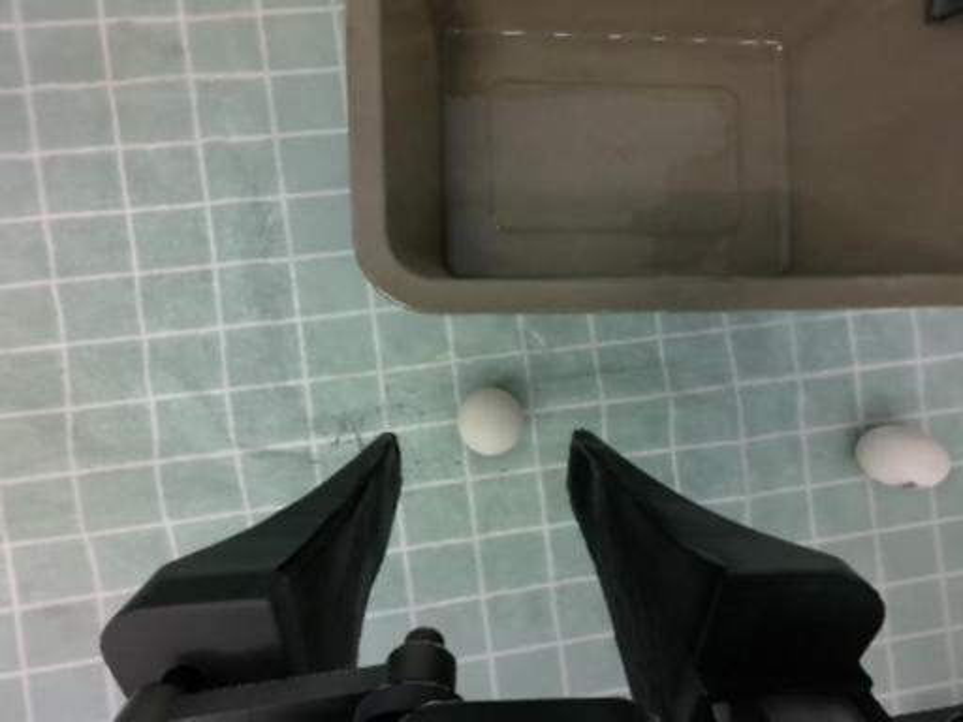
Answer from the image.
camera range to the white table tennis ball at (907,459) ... 220 millimetres
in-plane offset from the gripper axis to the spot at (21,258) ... left by 285 millimetres, up by 53 millimetres
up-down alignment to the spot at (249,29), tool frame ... up by 190 millimetres
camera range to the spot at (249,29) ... 228 millimetres
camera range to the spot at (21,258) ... 219 millimetres
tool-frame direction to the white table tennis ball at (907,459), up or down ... down
